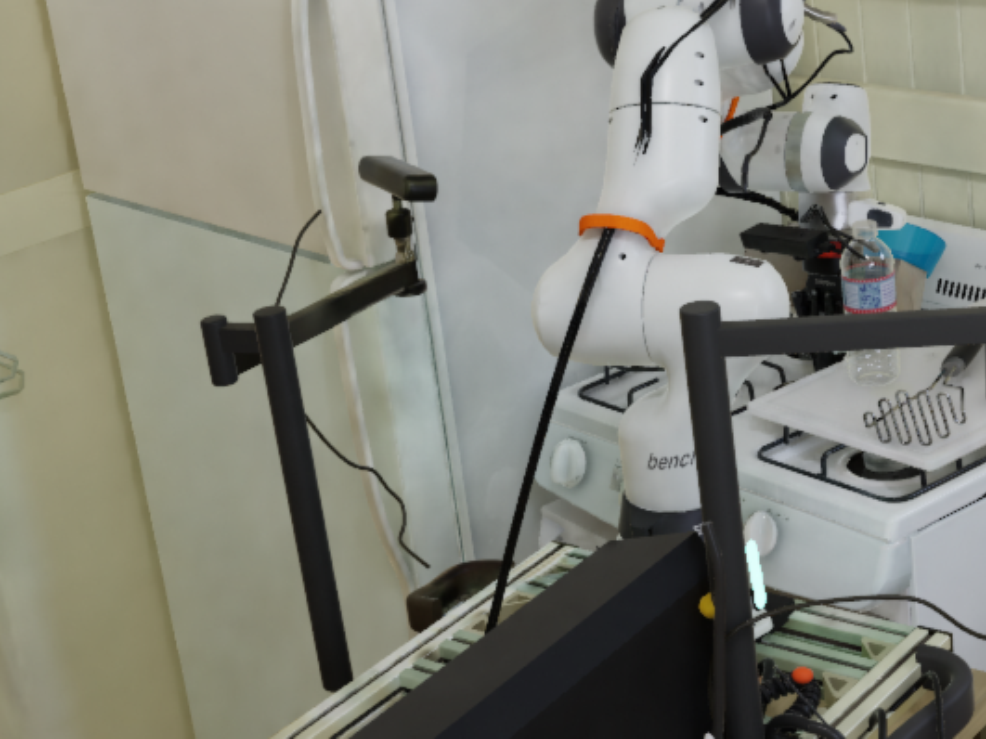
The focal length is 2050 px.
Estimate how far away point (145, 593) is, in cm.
334.1
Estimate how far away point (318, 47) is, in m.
2.43
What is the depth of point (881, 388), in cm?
243.5
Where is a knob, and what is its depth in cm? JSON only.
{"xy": [561, 463], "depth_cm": 259.5}
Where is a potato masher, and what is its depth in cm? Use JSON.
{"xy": [962, 353], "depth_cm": 243.0}
